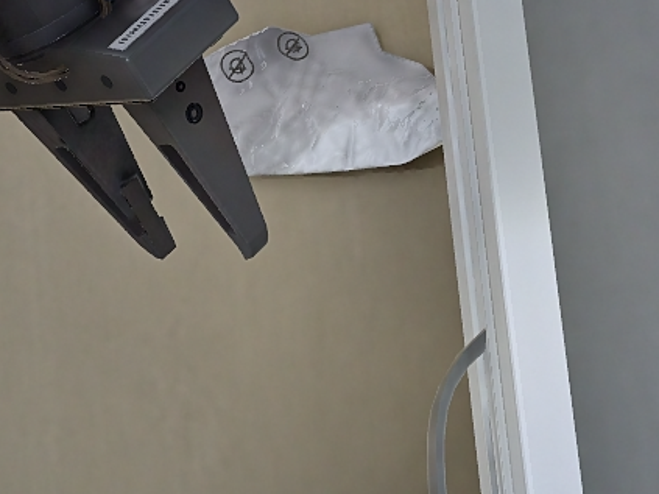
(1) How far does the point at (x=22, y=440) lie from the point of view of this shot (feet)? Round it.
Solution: around 5 ft
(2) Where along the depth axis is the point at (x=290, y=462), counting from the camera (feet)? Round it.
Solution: around 5 ft
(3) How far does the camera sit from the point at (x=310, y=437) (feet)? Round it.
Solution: around 5 ft
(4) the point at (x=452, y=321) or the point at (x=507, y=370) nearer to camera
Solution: the point at (x=507, y=370)
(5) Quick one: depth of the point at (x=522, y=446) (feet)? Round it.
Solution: around 4 ft
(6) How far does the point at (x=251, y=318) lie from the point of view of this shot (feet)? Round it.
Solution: around 5 ft
